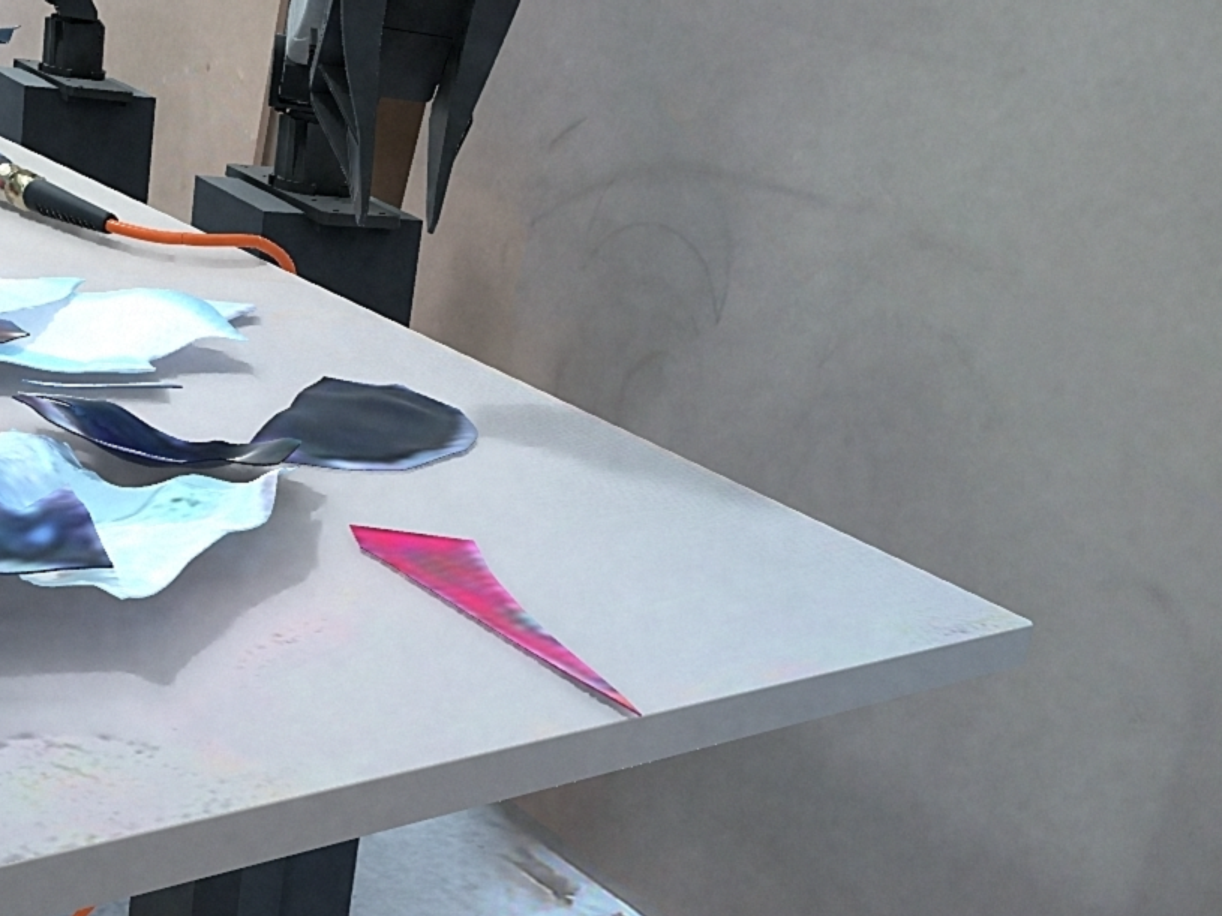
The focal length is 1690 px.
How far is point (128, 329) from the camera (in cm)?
84.0
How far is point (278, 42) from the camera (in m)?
1.323
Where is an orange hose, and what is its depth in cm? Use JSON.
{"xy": [282, 258], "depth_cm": 113.5}
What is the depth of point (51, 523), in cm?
53.8
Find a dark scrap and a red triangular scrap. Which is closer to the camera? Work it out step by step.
Dark scrap: pixel (369, 419), depth ≈ 80.8 cm
Red triangular scrap: pixel (452, 582), depth ≈ 62.5 cm
Depths: 62.5 < 80.8
Closer to the camera: red triangular scrap
